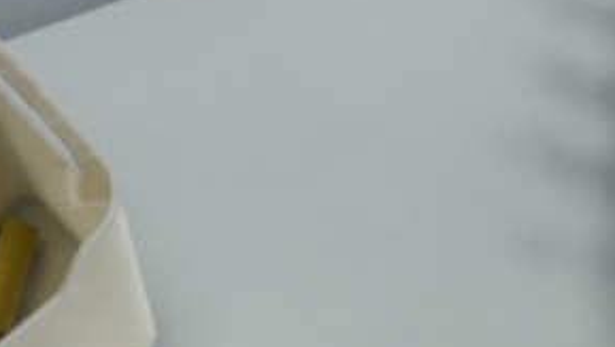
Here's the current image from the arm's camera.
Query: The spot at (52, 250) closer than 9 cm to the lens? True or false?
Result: false
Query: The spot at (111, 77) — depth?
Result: 27.4 cm
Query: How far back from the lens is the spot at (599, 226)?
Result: 26.8 cm
